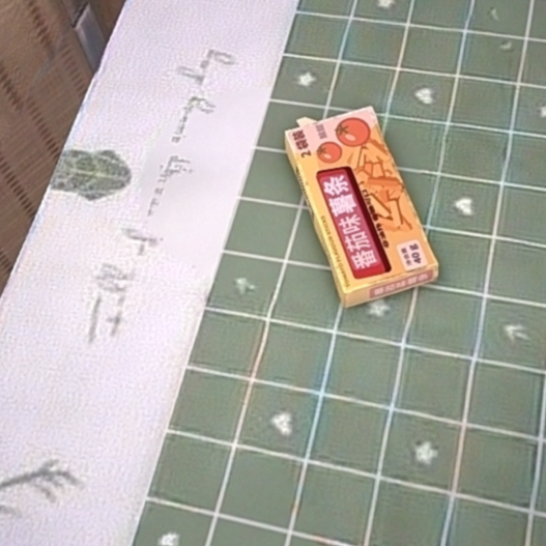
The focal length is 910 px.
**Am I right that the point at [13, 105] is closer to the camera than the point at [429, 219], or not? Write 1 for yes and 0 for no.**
0

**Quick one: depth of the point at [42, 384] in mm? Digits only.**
650

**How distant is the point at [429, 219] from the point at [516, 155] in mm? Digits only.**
87

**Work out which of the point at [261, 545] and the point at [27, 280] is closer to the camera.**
point at [261, 545]

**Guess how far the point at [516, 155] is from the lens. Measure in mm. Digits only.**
705

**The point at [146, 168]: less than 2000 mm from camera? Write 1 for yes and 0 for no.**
1

